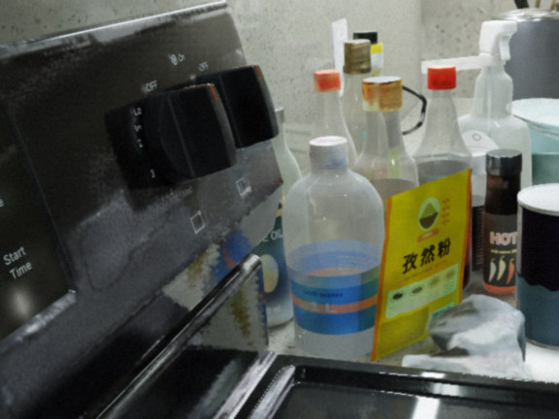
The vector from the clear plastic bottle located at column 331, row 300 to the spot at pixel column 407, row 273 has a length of 73 millimeters.
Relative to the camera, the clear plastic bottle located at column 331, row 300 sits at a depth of 727 millimeters.
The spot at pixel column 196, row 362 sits 518 millimeters from the camera.
